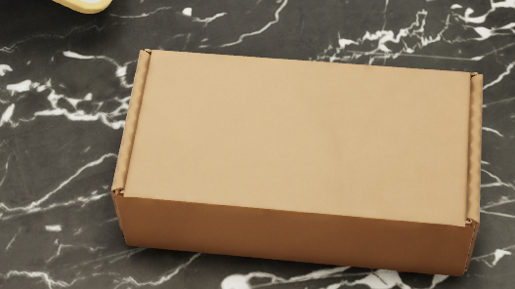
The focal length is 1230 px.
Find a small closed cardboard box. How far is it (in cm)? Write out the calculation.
Location: (232, 179)
Edges: (119, 149), (480, 175)
Size in the image = √((480 − 119)² + (175 − 149)²) = 362 px
Physical size ≈ 18.5 cm
Distance from the camera = focal length × physical size ÷ size in the image = 1230 × 18.5 ÷ 362 = 62.9 cm
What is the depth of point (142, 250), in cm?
66.6
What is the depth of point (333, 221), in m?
0.615
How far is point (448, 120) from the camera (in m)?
0.634
